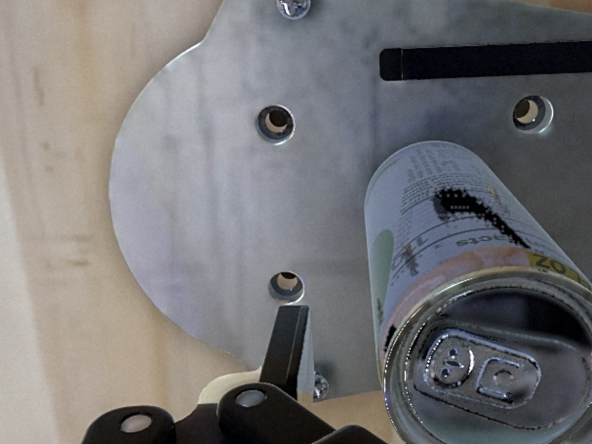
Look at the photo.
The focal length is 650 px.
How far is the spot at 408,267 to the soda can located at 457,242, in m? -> 0.013m
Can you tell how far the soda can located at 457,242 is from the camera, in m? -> 0.144m
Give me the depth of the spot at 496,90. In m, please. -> 0.247m
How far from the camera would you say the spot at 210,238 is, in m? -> 0.274m
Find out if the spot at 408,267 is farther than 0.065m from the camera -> Yep
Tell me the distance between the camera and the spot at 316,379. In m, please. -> 0.279m
